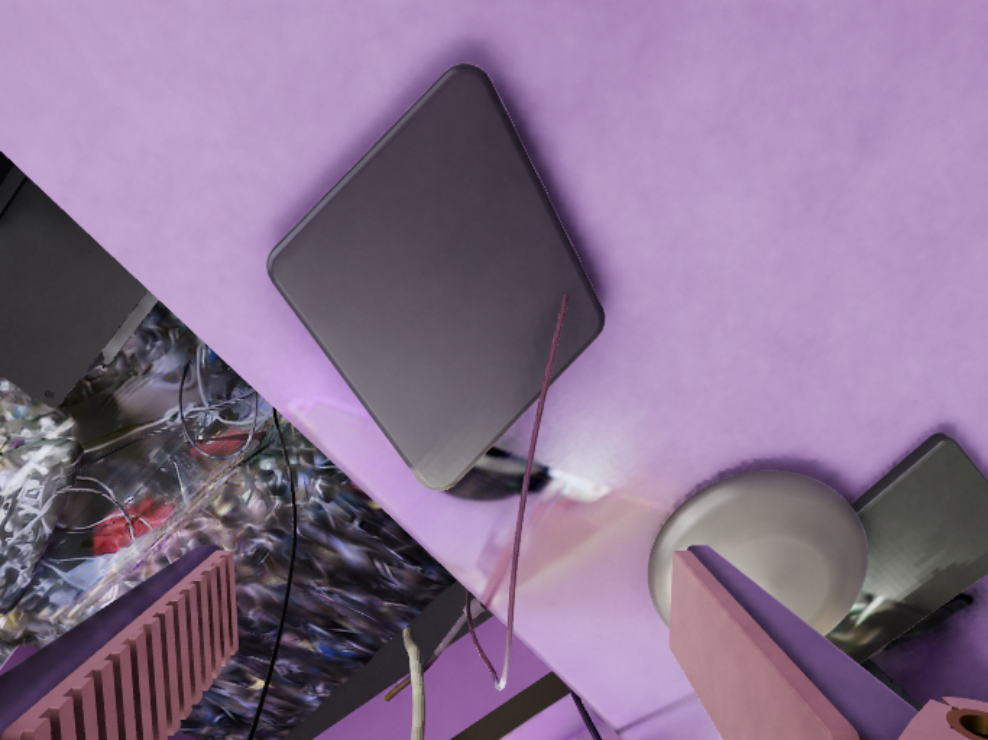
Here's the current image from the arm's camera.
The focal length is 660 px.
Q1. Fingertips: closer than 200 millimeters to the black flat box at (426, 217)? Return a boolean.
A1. true

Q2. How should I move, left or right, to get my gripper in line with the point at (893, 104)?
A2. right

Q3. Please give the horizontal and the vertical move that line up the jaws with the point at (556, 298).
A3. right: 27 millimeters and up: 59 millimeters

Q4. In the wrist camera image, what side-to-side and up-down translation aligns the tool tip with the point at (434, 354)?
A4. left: 9 millimeters and up: 42 millimeters

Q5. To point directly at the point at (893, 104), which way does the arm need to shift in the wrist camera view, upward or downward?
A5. up

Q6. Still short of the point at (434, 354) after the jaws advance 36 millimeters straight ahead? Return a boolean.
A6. true

